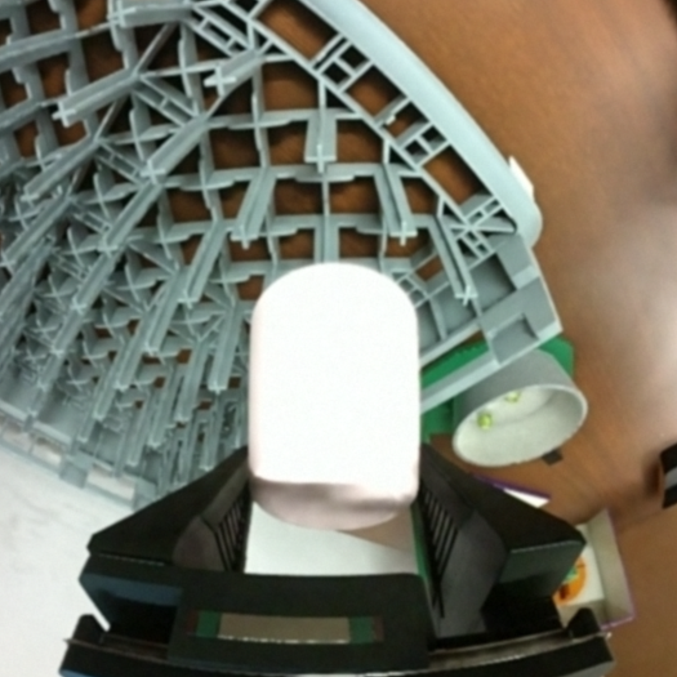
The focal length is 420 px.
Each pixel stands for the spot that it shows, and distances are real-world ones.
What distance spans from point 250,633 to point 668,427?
0.701 metres

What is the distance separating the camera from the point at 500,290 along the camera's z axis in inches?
11.01

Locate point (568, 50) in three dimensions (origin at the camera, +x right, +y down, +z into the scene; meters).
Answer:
(0.146, -0.183, 0.197)

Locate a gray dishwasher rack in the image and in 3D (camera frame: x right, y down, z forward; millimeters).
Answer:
(75, 406), at (-307, 77, 421)

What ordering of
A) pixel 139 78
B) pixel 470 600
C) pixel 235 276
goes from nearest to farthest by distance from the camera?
pixel 470 600, pixel 139 78, pixel 235 276

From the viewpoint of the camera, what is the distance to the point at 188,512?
89 mm

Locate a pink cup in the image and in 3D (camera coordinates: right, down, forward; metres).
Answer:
[363,387], at (0.008, 0.015, 0.132)

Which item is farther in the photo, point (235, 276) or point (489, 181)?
point (235, 276)

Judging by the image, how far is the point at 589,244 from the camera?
29.9cm

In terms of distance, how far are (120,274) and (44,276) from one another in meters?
0.088

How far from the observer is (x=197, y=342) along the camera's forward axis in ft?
1.135

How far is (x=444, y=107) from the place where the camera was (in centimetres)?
21.7

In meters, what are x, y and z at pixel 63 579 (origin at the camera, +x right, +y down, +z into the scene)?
(-0.309, 0.269, 0.348)

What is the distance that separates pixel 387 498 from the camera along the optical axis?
129mm

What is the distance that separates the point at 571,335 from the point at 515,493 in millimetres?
332

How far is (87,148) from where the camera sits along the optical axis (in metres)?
0.211

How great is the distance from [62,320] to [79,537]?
0.265 meters

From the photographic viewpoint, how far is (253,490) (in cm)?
12.9

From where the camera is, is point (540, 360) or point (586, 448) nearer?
point (540, 360)
